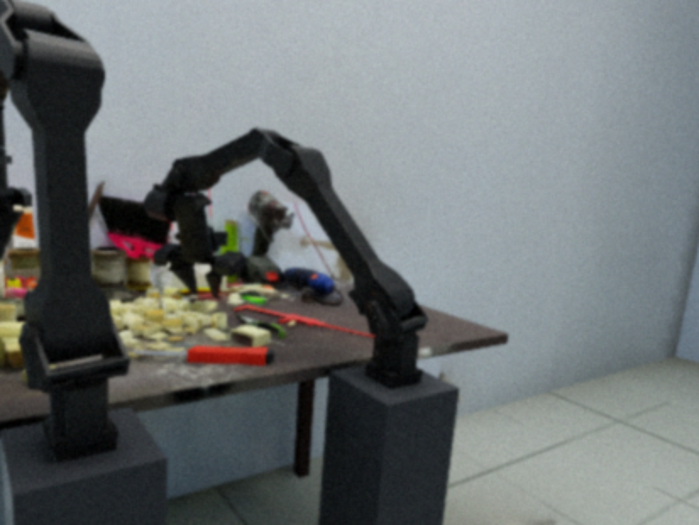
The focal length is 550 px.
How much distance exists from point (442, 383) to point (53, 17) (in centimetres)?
67.8

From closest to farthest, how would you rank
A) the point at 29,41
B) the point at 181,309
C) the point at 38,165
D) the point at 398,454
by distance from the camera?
the point at 29,41 < the point at 38,165 < the point at 398,454 < the point at 181,309

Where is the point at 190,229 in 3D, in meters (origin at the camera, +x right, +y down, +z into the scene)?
(-0.299, -0.060, 1.014)

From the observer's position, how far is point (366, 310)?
788mm

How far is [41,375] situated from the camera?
0.505 meters

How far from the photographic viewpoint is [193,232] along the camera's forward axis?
1018 millimetres

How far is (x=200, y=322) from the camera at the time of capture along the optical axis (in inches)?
39.22

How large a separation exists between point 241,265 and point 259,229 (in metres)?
0.362

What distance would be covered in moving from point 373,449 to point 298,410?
2.812 feet

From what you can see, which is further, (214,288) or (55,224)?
(214,288)

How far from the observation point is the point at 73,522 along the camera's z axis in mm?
503

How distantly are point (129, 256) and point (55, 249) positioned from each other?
755mm

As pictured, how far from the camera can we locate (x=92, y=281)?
551mm

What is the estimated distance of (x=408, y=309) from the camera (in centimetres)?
81.8

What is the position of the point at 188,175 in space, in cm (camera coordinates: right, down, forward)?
(-29.0, -15.5, 97.7)

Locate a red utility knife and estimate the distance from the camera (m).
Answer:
[236,356], 0.825 m

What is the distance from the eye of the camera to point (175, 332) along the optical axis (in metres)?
0.952

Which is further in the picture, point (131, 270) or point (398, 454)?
point (131, 270)
